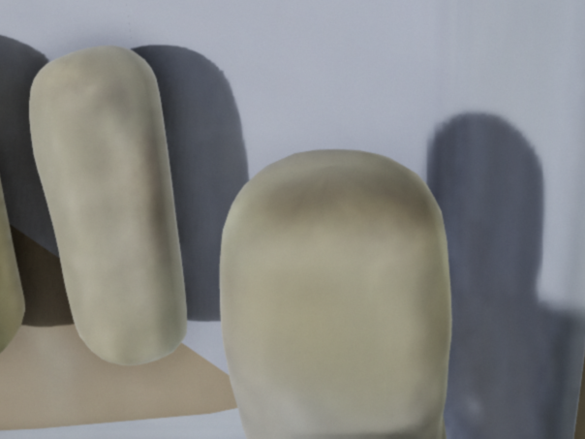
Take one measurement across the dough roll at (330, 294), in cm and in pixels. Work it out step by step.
True size ≈ 2.6 cm
Edges: (220, 294), (451, 294)
Apparent size = 451 − 220 = 231 px
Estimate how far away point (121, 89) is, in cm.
11.0
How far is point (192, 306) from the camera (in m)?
0.15
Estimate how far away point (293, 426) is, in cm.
7.6
